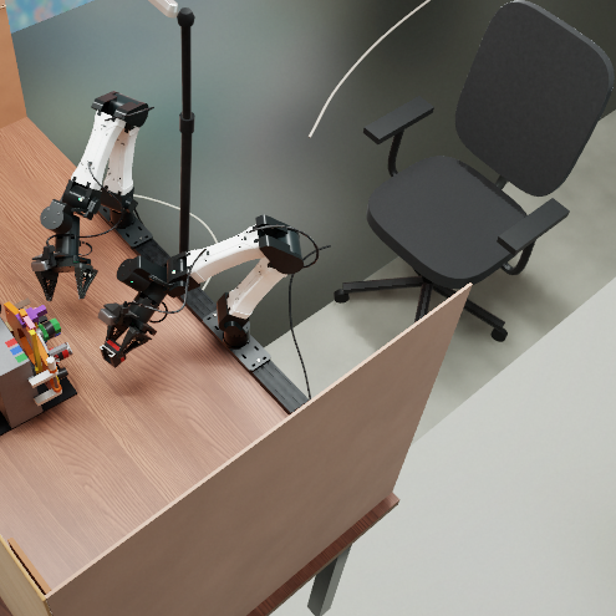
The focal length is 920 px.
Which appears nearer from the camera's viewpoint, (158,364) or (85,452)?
(85,452)

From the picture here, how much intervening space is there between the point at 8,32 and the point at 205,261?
1.00 metres

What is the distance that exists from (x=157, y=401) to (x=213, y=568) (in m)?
0.74

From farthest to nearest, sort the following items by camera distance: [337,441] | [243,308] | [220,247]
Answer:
[243,308], [220,247], [337,441]

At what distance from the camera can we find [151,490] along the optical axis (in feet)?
6.90

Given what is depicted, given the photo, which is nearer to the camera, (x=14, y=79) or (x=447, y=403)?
(x=14, y=79)

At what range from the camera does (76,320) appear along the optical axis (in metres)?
2.35

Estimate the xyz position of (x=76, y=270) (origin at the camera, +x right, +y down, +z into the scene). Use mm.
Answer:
(-544, -88, 2164)

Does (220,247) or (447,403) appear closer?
(220,247)

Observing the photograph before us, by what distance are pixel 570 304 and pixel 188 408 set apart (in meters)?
1.82

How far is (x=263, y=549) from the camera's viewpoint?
67.12 inches

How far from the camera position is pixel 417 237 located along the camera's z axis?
2980 millimetres

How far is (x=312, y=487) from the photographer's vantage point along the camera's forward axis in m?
1.66

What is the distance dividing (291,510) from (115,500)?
0.58 metres

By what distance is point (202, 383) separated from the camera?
2.28 metres

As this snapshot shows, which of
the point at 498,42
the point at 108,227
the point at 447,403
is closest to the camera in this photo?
the point at 108,227

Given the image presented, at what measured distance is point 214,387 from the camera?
227.6cm

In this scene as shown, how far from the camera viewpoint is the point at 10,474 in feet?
6.87

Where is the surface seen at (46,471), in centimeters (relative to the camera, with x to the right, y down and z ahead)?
(-59.4, 37.0, 210.7)

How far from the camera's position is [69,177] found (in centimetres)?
264.1

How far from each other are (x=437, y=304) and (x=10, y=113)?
5.384 ft

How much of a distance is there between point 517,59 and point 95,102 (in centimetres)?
135.3

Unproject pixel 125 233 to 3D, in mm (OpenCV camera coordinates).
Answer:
(-497, -203, 2497)
